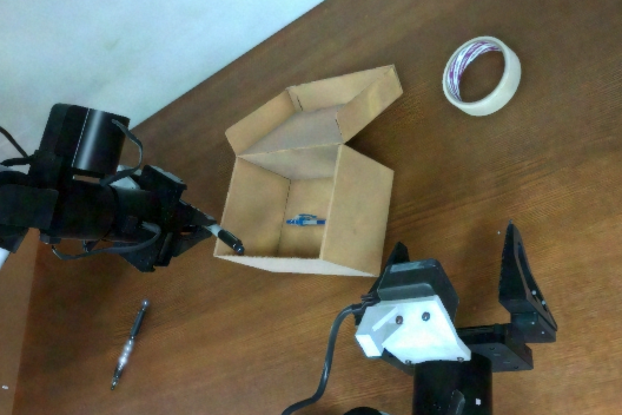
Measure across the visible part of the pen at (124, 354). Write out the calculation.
True size ≈ 14.6 cm
Edge pixels: (111, 390), (147, 299)
Size in the image = √((147 - 111)² + (390 - 299)²) = 98 px
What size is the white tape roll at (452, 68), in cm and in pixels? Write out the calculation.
True size ≈ 8.9 cm
Edge pixels: (453, 104), (509, 48)
Size in the image = √((509 - 453)² + (104 - 48)²) = 79 px
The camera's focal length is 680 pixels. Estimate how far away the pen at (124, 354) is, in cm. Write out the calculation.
Distance = focal length · true size / size in the image = 680 · 14.6 / 98 = 101.3 cm
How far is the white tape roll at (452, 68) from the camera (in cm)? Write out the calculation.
Distance = focal length · true size / size in the image = 680 · 8.9 / 79 = 76.6 cm
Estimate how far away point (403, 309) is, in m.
0.440
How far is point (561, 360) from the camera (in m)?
0.628
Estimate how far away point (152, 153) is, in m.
1.236
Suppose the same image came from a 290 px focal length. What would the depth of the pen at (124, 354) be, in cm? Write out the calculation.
Distance = focal length · true size / size in the image = 290 · 14.6 / 98 = 43.2 cm
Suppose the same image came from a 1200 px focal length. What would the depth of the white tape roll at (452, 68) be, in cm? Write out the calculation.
Distance = focal length · true size / size in the image = 1200 · 8.9 / 79 = 135.2 cm
